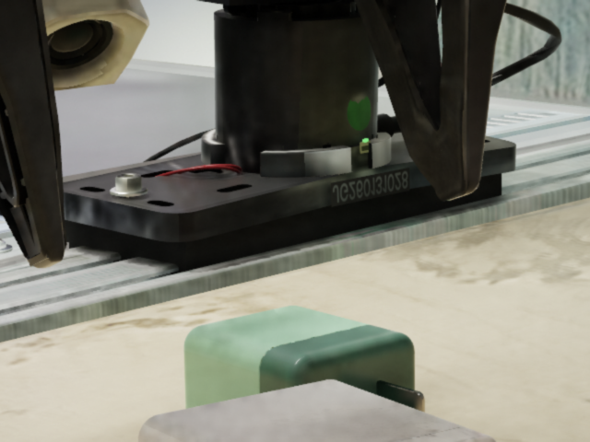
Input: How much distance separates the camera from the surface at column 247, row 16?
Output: about 0.778 meters
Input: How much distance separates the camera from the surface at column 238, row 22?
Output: about 0.770 meters
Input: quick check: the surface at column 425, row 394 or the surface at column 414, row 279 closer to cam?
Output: the surface at column 425, row 394
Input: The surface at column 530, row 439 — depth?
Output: about 0.516 meters
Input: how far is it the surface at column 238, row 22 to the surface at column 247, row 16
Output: about 0.009 meters
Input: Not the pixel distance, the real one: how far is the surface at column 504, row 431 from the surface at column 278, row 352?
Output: about 0.065 meters
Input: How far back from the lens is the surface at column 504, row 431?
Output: about 0.523 meters
